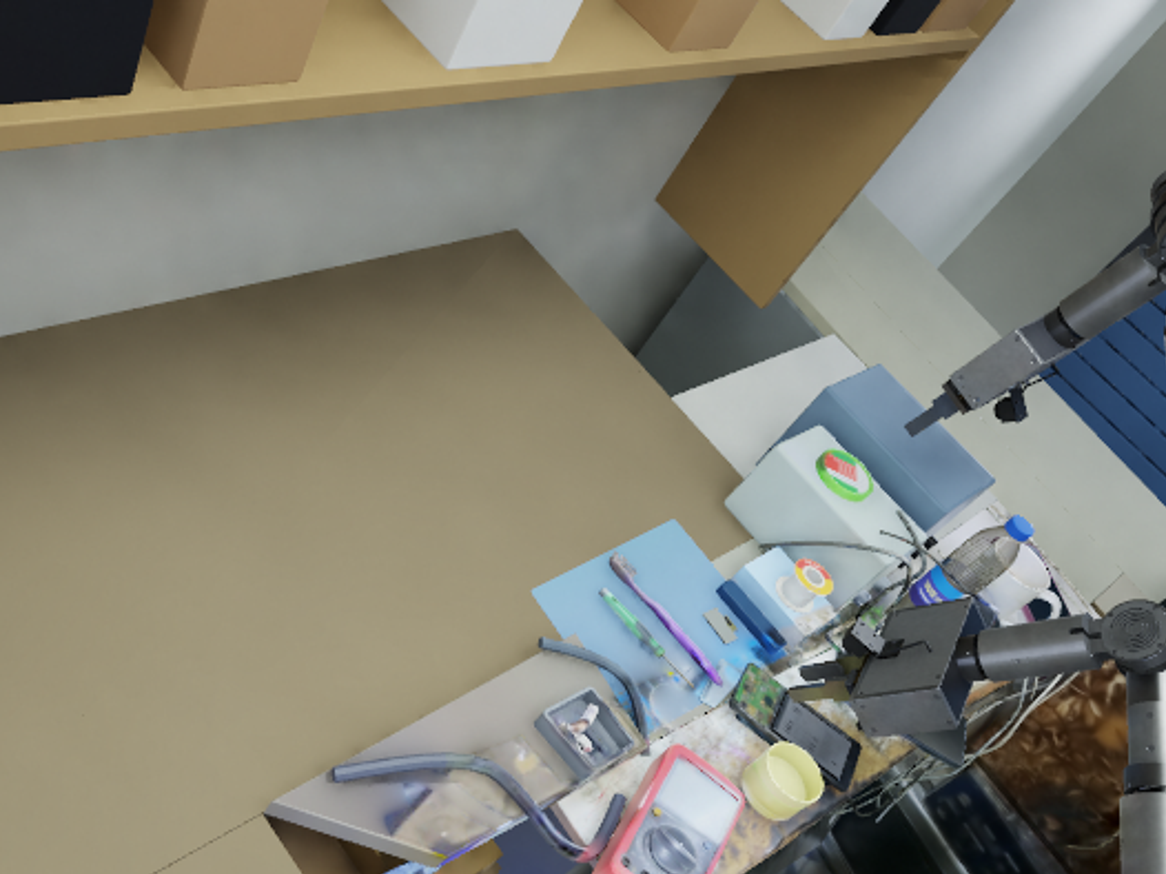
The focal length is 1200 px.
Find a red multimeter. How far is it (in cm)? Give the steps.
Position in the image: (672, 804)
Edges: (623, 818), (714, 867)
Size in the image = sqrt((714 - 623)^2 + (867 - 818)^2) = 103 px
True size ≈ 9.0 cm
Depth = focal length * true size / size in the image = 1200 * 9.0 / 103 = 104.9 cm
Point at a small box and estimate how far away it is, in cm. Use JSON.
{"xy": [748, 575], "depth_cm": 136.5}
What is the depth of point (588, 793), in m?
1.119
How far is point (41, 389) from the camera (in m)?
1.155
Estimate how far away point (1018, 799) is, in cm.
181.4
